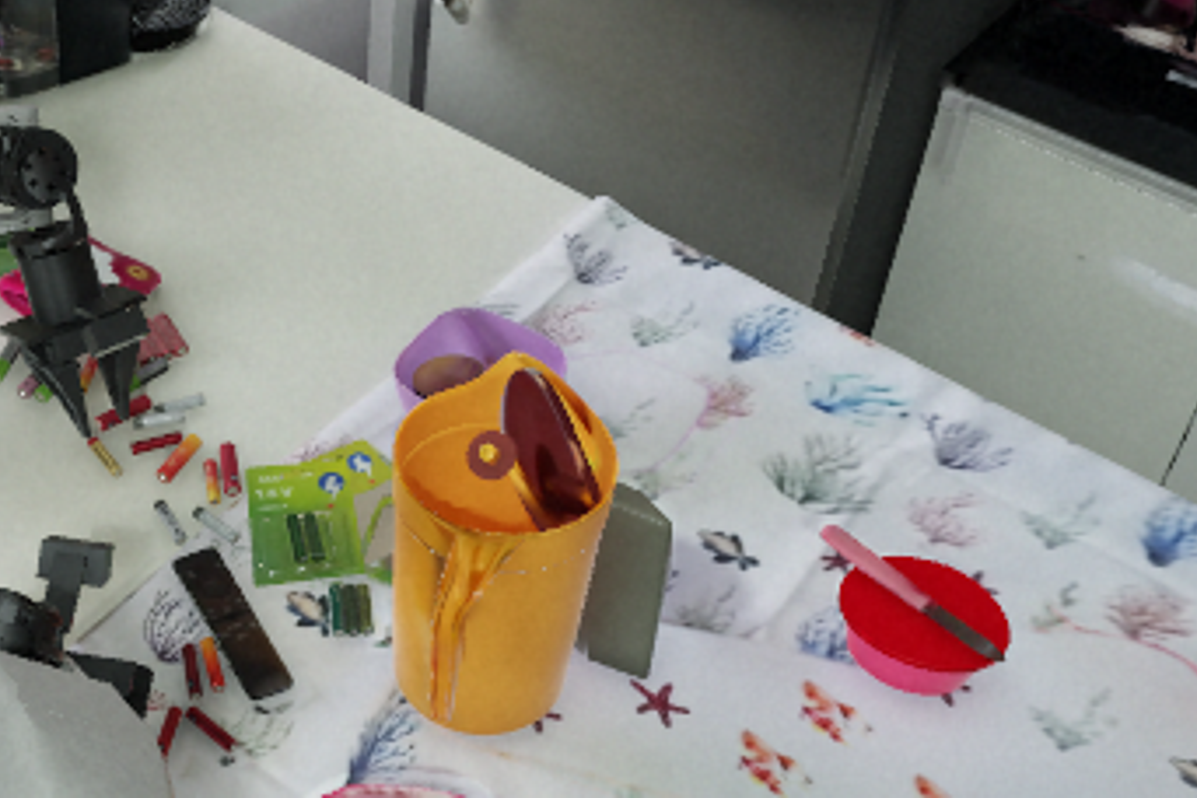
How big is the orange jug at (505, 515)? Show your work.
Real size ≈ 26.4 cm
Edges: (505, 357), (505, 734)
Size in pixels = 734 − 357 = 377 px
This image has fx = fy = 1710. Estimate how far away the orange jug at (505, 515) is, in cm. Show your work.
Distance from the camera = focal length × real size ÷ size in pixels = 1710 × 26.4 ÷ 377 = 119.7 cm
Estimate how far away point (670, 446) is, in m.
1.429
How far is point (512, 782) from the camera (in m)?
1.171
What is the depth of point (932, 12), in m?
2.213
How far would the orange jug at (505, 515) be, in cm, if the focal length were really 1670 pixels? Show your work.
Distance from the camera = focal length × real size ÷ size in pixels = 1670 × 26.4 ÷ 377 = 116.9 cm
